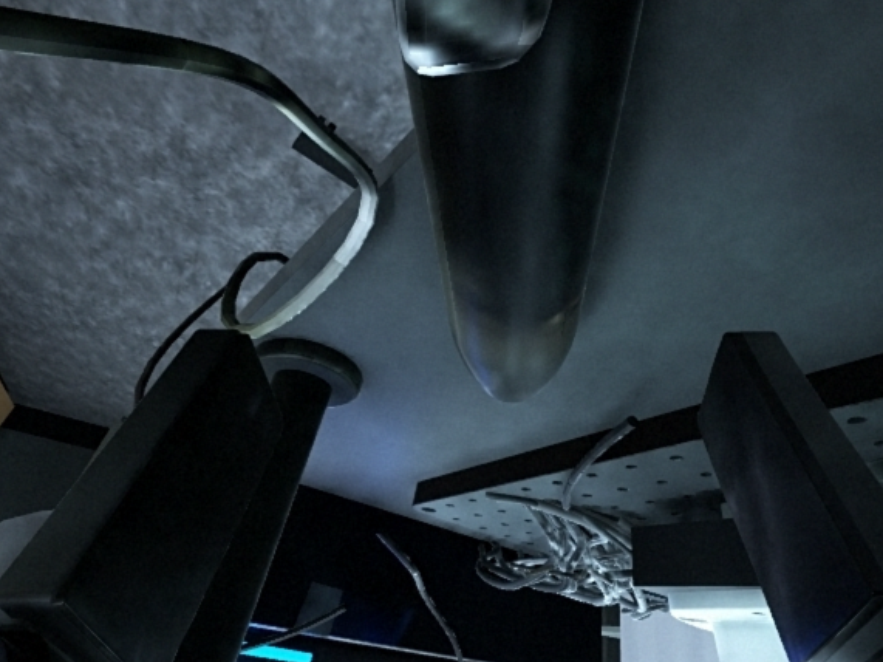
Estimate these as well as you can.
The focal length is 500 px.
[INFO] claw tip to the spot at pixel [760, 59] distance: 0.081 meters
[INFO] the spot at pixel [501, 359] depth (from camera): 0.132 meters
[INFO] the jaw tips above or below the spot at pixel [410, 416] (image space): above
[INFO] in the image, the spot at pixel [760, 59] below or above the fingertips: above
